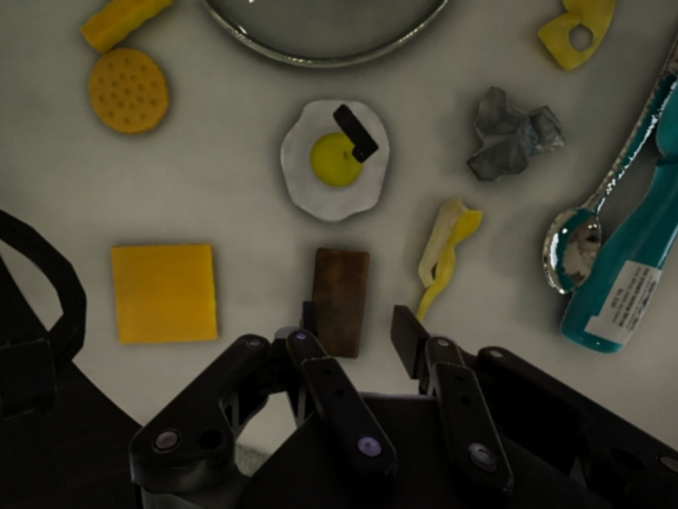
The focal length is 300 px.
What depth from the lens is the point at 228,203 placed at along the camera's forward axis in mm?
178

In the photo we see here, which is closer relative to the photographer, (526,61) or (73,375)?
(526,61)

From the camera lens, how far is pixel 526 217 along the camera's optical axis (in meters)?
0.20

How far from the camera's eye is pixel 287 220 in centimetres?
18.4

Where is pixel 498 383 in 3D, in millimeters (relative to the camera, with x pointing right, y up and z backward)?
(58, -49, -121)

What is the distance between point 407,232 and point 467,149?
0.06 metres

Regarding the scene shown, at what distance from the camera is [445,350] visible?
0.403ft

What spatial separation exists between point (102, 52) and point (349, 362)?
0.24 m

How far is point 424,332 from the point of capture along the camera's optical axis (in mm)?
139

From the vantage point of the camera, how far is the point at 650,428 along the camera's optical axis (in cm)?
22.9

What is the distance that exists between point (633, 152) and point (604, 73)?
5.0cm

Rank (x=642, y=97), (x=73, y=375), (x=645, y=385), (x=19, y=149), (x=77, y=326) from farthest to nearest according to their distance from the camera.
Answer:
(x=73, y=375)
(x=645, y=385)
(x=642, y=97)
(x=19, y=149)
(x=77, y=326)

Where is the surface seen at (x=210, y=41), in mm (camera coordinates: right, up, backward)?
(-78, 126, -167)

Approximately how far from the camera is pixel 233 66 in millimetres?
170

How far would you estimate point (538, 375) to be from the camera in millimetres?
113

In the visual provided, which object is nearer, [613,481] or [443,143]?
[613,481]

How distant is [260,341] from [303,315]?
35mm
